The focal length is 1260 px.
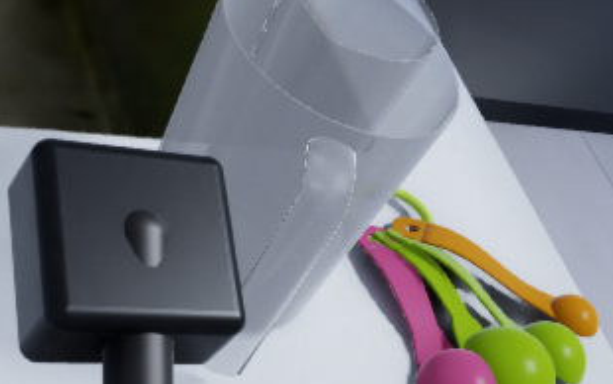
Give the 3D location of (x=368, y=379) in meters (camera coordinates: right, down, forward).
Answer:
(0.025, 0.076, 0.516)

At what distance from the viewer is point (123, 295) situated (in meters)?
0.250

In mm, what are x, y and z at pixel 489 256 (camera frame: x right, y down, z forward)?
(85, 30, 584)

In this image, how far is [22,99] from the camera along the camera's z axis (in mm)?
868

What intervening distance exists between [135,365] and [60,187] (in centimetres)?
3.8

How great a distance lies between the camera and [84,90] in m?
0.901

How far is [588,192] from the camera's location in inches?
84.94

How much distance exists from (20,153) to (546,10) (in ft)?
4.913

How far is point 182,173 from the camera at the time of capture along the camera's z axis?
0.271 metres

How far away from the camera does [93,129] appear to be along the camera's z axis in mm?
877

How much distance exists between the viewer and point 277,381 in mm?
495

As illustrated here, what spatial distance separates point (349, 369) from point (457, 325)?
0.190 feet

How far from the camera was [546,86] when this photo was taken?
2.060 meters

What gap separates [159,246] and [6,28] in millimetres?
689

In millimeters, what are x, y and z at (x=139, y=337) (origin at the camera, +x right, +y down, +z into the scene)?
(-33, 29, 252)

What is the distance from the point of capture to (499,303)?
1.920 ft
